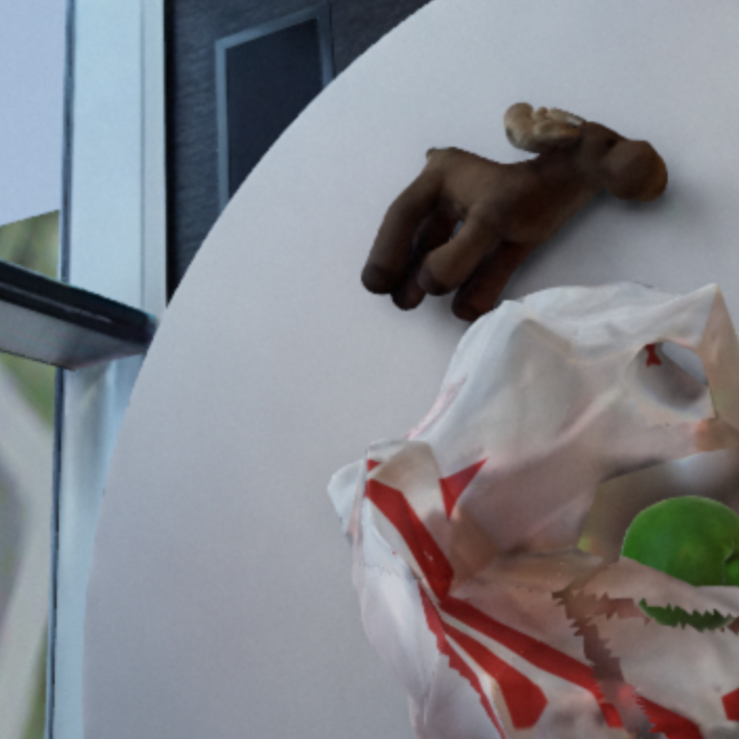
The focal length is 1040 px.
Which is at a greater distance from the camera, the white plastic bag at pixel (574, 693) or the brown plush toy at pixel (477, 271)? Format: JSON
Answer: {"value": "brown plush toy"}
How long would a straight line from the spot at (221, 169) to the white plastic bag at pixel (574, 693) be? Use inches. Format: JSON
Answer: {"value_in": 61.4}
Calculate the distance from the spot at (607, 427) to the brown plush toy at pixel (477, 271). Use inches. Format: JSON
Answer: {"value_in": 8.2}
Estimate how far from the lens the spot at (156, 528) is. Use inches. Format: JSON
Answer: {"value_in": 33.0}
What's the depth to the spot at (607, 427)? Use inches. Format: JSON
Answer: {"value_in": 21.0}
